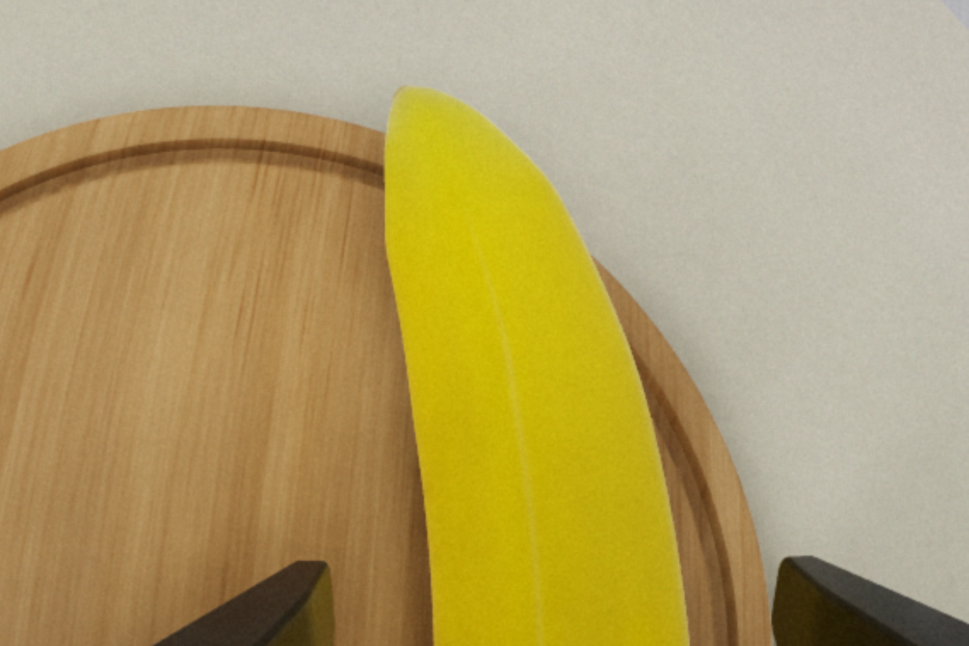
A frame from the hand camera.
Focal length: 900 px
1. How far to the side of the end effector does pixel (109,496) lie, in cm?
My estimate is 6.6cm left.
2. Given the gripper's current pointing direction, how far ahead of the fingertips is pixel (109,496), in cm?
2.1cm.
